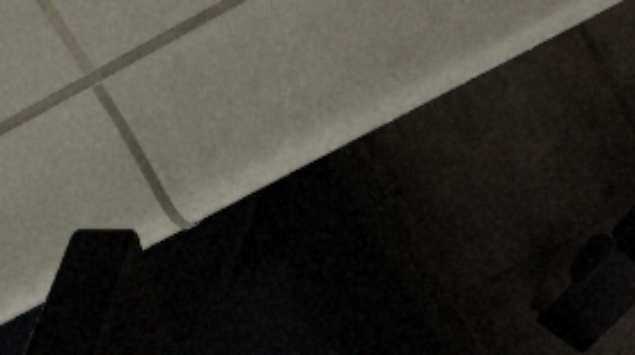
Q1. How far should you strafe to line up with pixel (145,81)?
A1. Left 9.8 cm

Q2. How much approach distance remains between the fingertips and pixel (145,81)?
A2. ~13.9 cm

